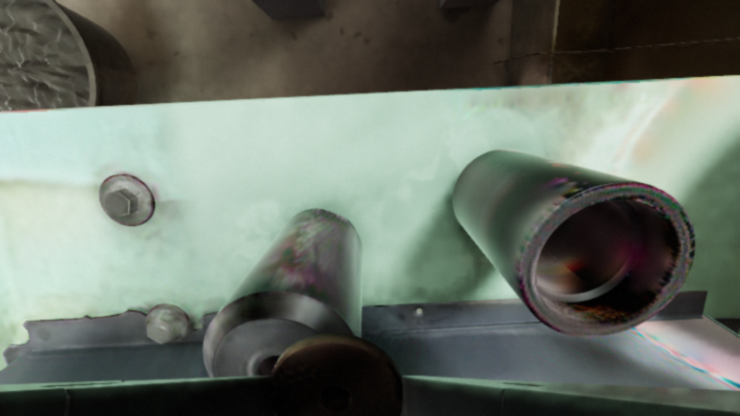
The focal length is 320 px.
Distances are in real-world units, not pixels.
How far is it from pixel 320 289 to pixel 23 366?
0.787 feet

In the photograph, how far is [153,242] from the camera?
7.64 inches

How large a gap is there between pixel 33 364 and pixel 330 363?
259mm

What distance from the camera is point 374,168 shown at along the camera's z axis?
0.592 feet

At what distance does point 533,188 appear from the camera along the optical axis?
11.1cm

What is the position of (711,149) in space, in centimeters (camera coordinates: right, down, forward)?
(18.9, -3.2, 17.7)

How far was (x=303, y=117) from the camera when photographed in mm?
173

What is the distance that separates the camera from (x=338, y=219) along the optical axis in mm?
180

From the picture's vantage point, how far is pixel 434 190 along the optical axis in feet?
0.604

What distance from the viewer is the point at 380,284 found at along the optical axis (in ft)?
0.662

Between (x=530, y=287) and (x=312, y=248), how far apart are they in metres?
0.082

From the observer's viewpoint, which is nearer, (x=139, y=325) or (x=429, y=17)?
(x=139, y=325)

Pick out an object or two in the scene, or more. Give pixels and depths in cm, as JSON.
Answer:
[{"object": "dark hollow cylinder", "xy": [622, 247], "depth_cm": 11.7}, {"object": "metal bolt", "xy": [163, 325], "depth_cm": 19.8}, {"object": "round bolt", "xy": [124, 204], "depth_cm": 17.8}]

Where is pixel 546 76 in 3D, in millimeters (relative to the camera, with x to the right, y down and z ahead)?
(382, -284, 688)

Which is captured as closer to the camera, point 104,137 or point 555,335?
point 104,137

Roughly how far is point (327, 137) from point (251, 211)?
2.48 inches

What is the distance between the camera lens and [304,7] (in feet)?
2.484

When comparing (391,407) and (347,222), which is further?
(347,222)
